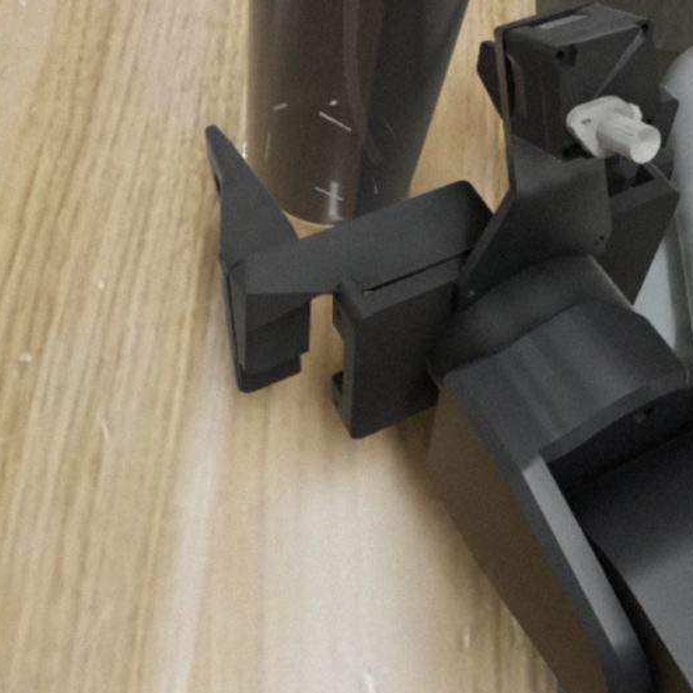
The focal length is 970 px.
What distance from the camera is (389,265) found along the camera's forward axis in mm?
245

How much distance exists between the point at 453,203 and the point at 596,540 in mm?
93

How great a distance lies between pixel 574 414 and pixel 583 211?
0.169 feet

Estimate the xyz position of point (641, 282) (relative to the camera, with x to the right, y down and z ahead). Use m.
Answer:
(0.092, -0.020, 0.297)

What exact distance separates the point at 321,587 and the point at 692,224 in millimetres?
444

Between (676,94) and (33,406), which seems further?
(676,94)

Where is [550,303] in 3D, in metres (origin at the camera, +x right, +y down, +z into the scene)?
(0.052, -0.011, 0.243)

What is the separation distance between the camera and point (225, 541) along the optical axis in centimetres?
30.9

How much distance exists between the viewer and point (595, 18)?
7.54 inches

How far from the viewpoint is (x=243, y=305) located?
244mm

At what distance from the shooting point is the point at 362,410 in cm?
27.5

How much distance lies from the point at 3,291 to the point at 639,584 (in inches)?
8.94

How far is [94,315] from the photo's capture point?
0.333 m

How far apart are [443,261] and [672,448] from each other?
0.235 feet

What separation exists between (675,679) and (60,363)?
0.210 metres

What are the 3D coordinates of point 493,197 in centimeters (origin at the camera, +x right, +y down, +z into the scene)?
(5.7, -5.7, 36.7)

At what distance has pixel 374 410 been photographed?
10.99 inches

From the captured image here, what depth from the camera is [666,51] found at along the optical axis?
153.8 centimetres

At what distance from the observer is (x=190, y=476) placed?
1.036ft
